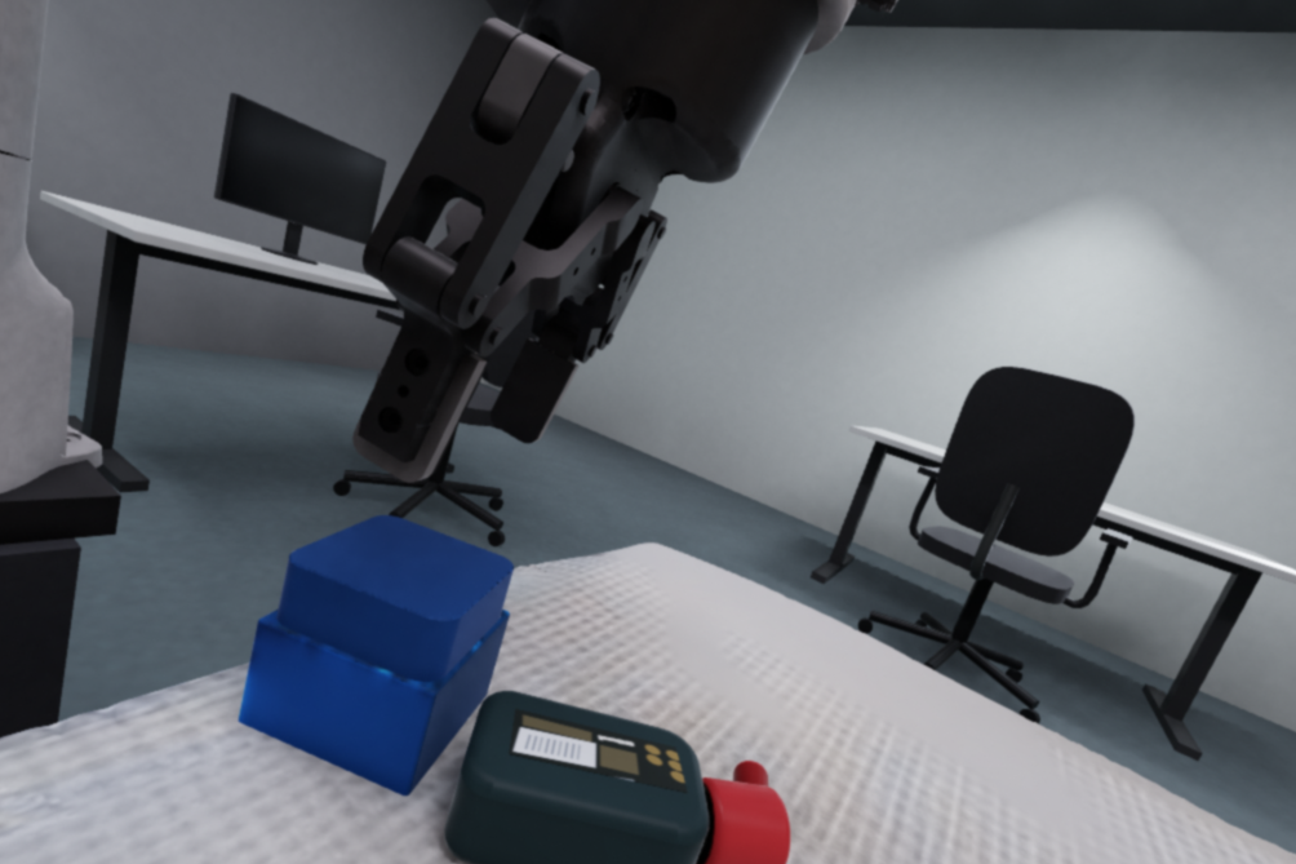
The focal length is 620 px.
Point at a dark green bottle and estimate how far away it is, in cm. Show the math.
Location: (582, 810)
Endpoints: (461, 769), (713, 832)
Span in pixels = √((713 - 461)² + (832 - 769)²) = 260 px
Real span ≈ 7.6 cm
Depth = focal length · real span / span in pixels = 620 · 7.6 / 260 = 18.1 cm
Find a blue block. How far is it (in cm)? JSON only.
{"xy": [411, 628], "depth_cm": 18.8}
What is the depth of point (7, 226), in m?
0.25
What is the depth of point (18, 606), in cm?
26.4
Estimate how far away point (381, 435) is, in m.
0.15
